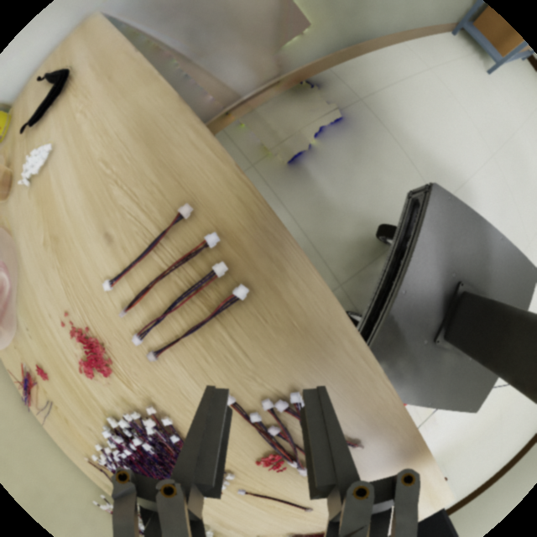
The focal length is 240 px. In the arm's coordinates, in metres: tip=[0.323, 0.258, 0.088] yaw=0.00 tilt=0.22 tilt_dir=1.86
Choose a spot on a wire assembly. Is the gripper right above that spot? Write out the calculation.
Wire assembly: at (208, 238)
Spot straight below the gripper: (272, 345)
Offset right in the picture ≈ -0.051 m
Offset up in the picture ≈ 0.089 m
Picture right, in the arm's axes = (cos(yaw), sin(yaw)) = (cos(0.00), sin(0.00)) = (1.000, 0.000)
Picture up, in the arm's axes = (-sin(yaw), cos(yaw)) = (0.000, 1.000)
Move = offset right × picture right + offset up × picture up = -0.051 × (1.000, 0.000) + 0.089 × (0.000, 1.000) = (-0.051, 0.089) m
New position = tip + move = (0.323, 0.258) + (-0.051, 0.089) = (0.272, 0.347) m
Distance to move = √((-0.051)² + 0.089²) = 0.103 m
Lined up (within 0.02 m)? 0.103 ≥ 0.02, so no
